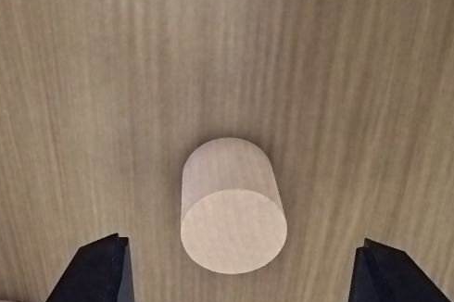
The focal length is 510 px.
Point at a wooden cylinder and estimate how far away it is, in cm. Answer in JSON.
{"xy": [237, 196], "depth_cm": 13.3}
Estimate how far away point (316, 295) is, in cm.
19.1
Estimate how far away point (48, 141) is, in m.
0.159
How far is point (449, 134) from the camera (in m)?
0.159
